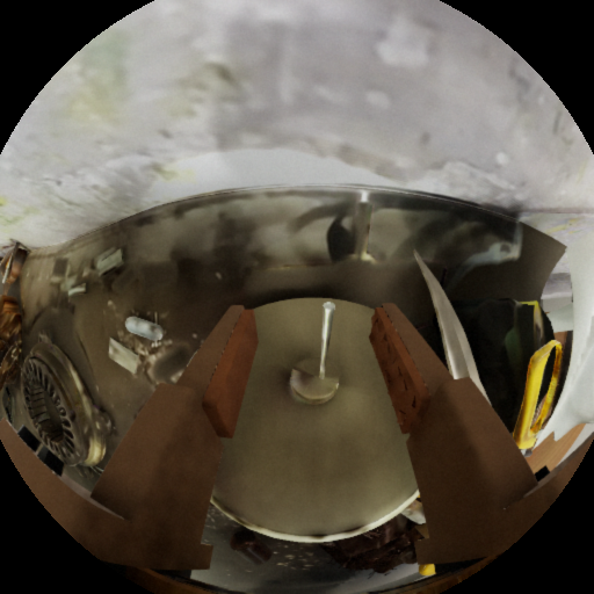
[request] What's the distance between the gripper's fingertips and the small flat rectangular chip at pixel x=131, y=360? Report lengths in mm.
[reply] 127 millimetres
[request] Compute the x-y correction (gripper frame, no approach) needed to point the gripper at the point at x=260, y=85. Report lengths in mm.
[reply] Left 15 millimetres, up 71 millimetres
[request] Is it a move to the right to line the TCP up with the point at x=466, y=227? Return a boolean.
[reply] True
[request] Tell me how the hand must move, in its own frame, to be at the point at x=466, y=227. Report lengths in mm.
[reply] Right 101 millimetres, up 28 millimetres, forward 66 millimetres
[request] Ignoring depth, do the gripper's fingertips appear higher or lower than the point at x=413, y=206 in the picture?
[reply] Lower
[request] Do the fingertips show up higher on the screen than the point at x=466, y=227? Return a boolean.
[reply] False
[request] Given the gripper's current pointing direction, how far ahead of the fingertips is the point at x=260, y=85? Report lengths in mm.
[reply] 8 millimetres
